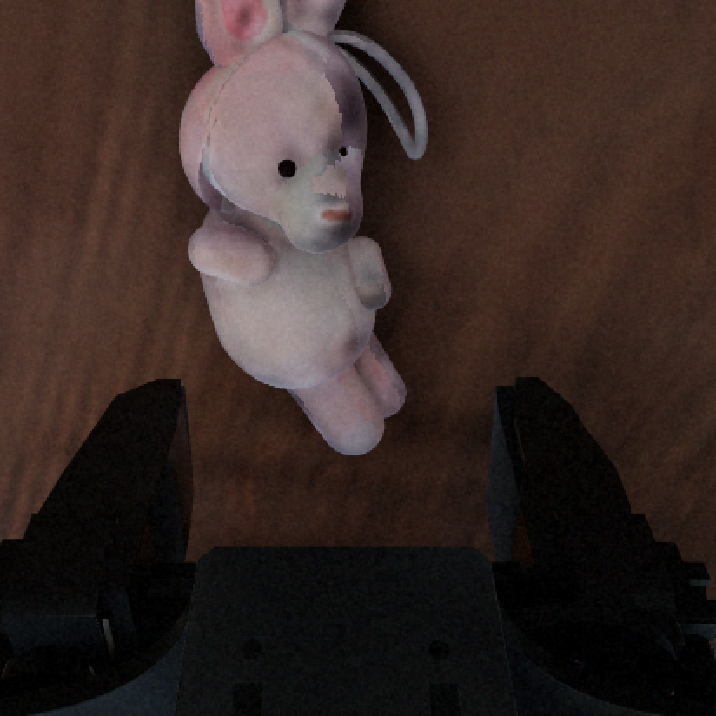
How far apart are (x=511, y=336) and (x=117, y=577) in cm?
12.8

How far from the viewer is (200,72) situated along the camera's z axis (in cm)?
17.5

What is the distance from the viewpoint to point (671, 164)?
0.642 feet

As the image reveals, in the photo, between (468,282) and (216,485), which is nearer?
(468,282)

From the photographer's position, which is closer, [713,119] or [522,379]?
[522,379]

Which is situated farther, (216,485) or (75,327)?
(216,485)

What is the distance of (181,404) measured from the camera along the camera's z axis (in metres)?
0.15

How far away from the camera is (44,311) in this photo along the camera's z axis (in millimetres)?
204

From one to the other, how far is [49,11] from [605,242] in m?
0.12

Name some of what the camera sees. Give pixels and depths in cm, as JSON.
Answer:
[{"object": "pink plush rabbit", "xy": [296, 306], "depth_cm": 17.6}]

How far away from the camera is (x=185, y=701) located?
0.08 meters

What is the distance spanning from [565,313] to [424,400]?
4.1 centimetres

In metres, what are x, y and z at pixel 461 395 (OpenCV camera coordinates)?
(0.026, 0.009, 0.230)

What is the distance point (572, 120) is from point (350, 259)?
0.05m

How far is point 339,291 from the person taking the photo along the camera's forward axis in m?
0.18

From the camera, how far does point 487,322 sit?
217 mm

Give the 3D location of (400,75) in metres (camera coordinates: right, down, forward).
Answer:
(0.008, -0.051, 0.164)

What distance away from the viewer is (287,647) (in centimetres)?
8.2
